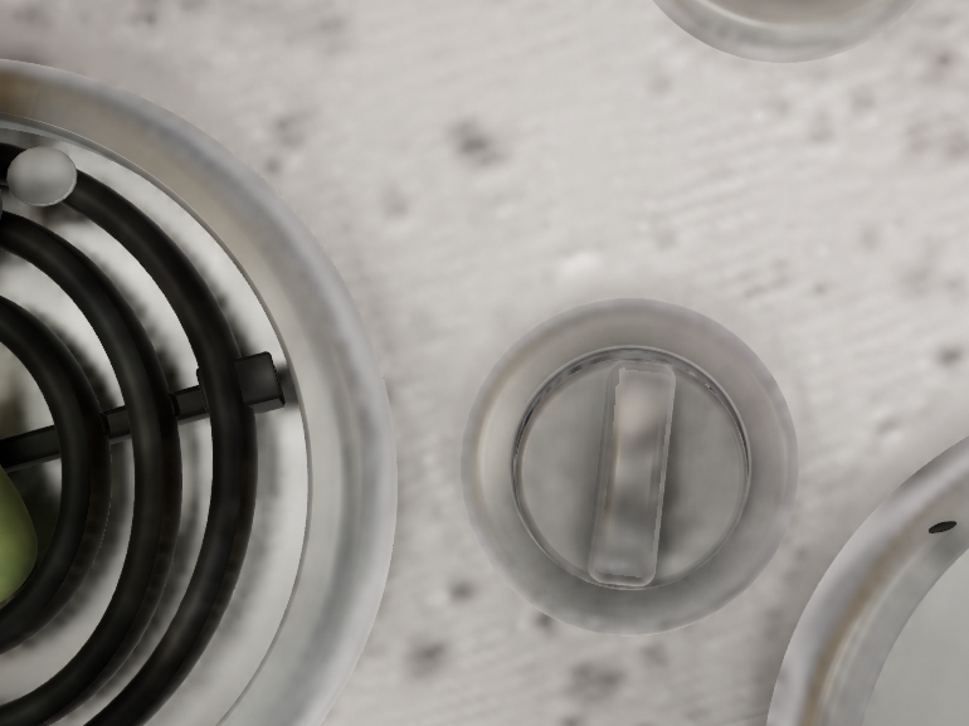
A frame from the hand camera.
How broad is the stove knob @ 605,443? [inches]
1.4in.

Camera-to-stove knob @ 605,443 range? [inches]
5.8in.

